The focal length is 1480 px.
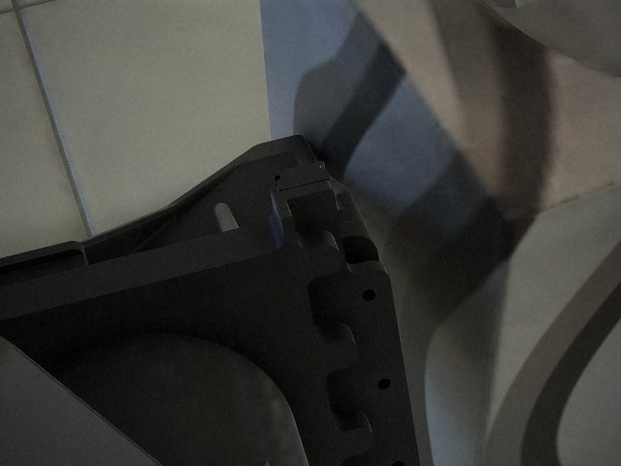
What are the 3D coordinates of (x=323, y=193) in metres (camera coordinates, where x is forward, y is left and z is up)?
(0.248, -0.002, 0.007)

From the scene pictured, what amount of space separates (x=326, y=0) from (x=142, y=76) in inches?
6.42

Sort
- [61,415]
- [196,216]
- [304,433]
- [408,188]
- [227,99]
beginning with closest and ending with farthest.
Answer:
[61,415], [304,433], [408,188], [196,216], [227,99]

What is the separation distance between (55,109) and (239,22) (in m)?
0.064

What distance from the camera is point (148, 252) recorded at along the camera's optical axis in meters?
0.252

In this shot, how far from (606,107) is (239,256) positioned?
73 millimetres

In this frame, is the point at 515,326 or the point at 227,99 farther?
the point at 227,99

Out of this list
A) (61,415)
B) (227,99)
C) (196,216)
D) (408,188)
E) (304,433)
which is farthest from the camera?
(227,99)

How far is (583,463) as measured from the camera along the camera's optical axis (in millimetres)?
339

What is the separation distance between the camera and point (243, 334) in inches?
9.95

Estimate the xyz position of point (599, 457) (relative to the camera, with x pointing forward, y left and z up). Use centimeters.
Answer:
(34.1, -6.6, -5.2)

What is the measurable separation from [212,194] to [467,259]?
0.074 m

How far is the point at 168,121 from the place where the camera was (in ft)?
1.442

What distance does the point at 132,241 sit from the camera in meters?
0.309

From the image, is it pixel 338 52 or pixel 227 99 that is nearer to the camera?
pixel 338 52

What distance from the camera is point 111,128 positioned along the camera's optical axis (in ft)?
1.438

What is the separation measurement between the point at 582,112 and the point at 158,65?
0.212 metres

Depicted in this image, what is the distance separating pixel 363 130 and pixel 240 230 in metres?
0.061

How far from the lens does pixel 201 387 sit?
0.238m

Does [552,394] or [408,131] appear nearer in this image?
[408,131]

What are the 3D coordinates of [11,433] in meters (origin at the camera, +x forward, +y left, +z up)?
(0.134, 0.027, -0.018)

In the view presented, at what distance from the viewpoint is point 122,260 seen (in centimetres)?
25.1

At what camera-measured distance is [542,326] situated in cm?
28.3
